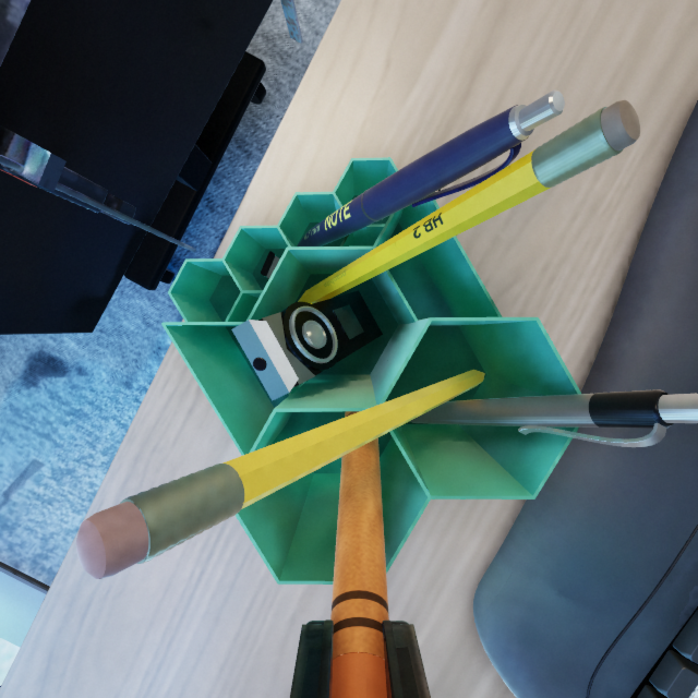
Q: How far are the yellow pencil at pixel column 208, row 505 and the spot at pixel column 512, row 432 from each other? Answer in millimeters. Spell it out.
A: one hundred eighteen millimetres
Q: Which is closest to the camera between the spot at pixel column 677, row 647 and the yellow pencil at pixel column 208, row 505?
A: the yellow pencil at pixel column 208, row 505
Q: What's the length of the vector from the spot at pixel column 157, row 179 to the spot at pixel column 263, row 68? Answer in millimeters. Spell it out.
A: five hundred seventy-six millimetres
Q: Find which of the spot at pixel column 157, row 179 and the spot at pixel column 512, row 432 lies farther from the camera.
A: the spot at pixel column 157, row 179
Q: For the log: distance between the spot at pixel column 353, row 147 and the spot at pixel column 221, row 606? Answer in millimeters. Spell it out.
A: two hundred forty-seven millimetres
